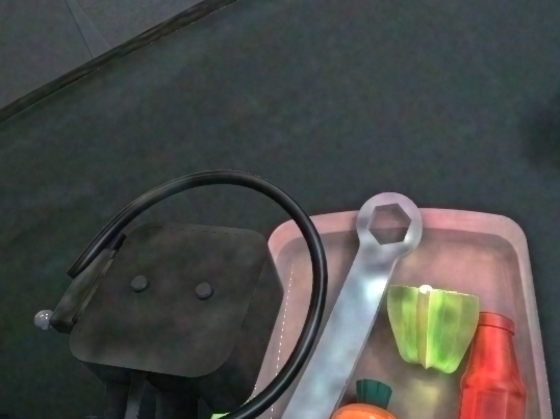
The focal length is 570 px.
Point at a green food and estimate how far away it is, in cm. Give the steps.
Position in the image: (416, 319)
Edge pixels: (389, 318), (472, 337)
Size in pixels = sqrt((472 - 389)**2 + (337 - 318)**2) = 85 px
Physical size ~ 4.2 cm
Depth = focal length * physical size / size in pixels = 570 * 4.2 / 85 = 28.2 cm
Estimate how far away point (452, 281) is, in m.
0.32
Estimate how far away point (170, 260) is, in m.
0.17
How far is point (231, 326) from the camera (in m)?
0.15
